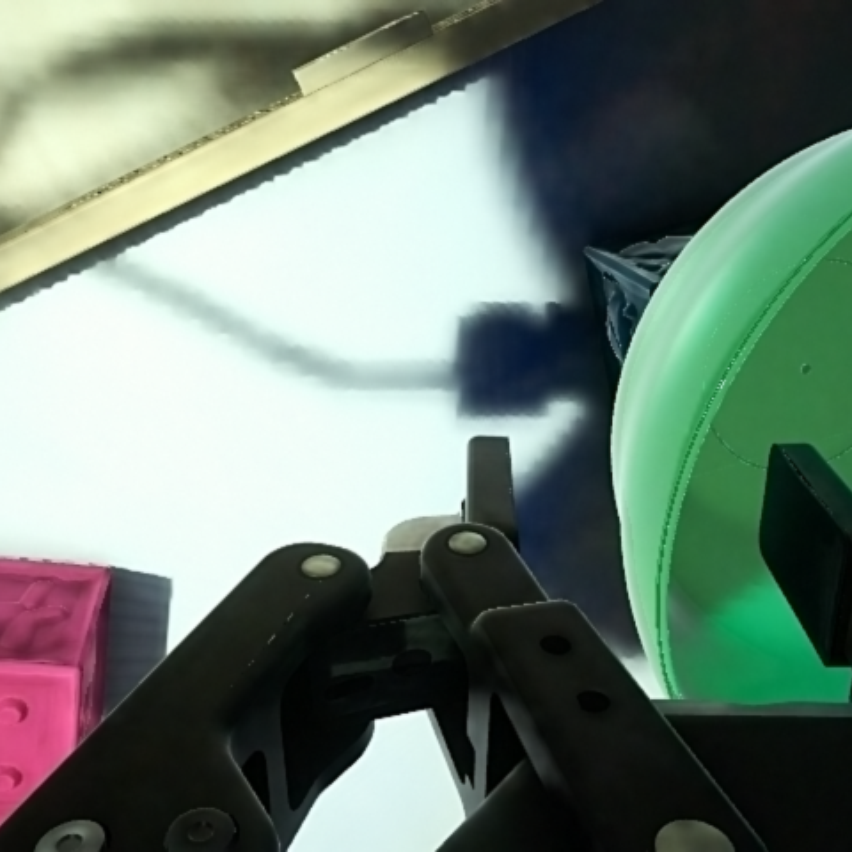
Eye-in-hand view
How much should the hand move up or down, in its own frame, to line up with the spot at 2,636? Report lengths in mm. Answer: 69 down
how much further does the gripper need to advance to be level with the spot at 2,636
Report lengths in mm. Answer: 54
How do I get my jaws over to the spot at 748,139? Need all three directions. Report lengths in mm. Answer: 50 right, 51 up, 130 forward
How far to the side of the end effector does the spot at 125,345 lie? Report lengths in mm. Answer: 126 left
